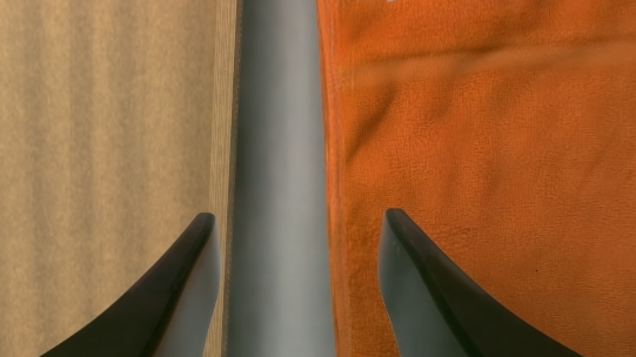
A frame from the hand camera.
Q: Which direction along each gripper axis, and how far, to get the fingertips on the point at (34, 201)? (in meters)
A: left: 0.122 m, down: 0.031 m, forward: 0.058 m
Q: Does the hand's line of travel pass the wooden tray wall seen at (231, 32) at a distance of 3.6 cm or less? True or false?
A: false
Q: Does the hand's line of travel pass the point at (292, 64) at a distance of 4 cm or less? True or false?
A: true
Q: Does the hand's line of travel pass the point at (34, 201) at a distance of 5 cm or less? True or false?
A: false
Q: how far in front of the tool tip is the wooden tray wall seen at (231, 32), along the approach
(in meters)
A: 0.072 m
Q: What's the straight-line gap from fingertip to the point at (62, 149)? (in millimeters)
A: 127 mm
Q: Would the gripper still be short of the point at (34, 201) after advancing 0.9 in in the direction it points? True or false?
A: true
